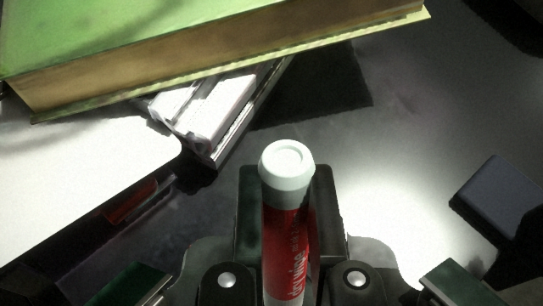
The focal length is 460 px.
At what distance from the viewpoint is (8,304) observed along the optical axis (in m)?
1.027

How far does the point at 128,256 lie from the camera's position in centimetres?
25.1

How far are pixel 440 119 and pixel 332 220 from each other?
0.205m

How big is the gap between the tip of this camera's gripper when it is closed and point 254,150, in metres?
0.142

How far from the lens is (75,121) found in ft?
0.787

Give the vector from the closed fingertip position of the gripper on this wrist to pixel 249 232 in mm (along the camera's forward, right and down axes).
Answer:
(-29, -10, 9)

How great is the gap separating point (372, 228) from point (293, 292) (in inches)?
3.91

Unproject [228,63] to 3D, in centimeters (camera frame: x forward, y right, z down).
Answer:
(23.7, -2.2, -4.7)

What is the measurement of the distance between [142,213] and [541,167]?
0.242 meters

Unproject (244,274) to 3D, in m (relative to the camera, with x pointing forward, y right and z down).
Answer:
(0.099, -0.006, 0.026)

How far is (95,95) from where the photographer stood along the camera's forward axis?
0.235 m

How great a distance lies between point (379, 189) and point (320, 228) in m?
0.167

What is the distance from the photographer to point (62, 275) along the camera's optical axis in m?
0.246

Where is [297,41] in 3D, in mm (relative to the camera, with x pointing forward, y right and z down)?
(239, 14, -58)

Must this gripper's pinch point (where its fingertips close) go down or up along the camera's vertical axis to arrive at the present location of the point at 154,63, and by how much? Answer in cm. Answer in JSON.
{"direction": "up", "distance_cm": 5.5}

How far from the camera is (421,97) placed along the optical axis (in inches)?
11.82

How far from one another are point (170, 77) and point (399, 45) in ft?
0.550

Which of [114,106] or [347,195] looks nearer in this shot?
[114,106]

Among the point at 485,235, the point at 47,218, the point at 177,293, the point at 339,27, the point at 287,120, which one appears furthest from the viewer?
the point at 287,120

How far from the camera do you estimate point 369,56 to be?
1.031ft

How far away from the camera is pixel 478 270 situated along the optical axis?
0.824 feet

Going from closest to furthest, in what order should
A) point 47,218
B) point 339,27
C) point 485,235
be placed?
1. point 47,218
2. point 339,27
3. point 485,235

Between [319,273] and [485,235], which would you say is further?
[485,235]

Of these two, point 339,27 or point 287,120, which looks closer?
point 339,27

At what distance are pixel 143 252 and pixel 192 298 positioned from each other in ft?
0.532

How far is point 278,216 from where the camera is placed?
5.35 inches

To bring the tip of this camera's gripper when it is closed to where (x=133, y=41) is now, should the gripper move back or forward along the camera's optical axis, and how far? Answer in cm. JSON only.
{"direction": "forward", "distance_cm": 6.9}
